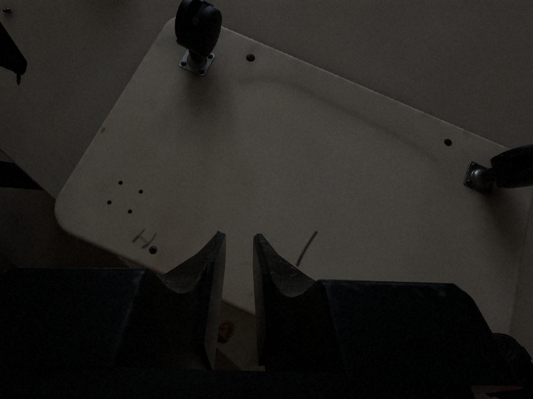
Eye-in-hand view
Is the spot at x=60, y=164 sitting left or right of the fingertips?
left
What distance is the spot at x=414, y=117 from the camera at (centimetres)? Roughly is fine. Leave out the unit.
31
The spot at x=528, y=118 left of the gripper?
no
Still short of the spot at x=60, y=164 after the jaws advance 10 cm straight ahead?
yes
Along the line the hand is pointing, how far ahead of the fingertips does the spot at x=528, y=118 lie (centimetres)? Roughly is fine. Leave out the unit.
23
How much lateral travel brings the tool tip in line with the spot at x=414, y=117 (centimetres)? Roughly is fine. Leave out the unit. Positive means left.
-21
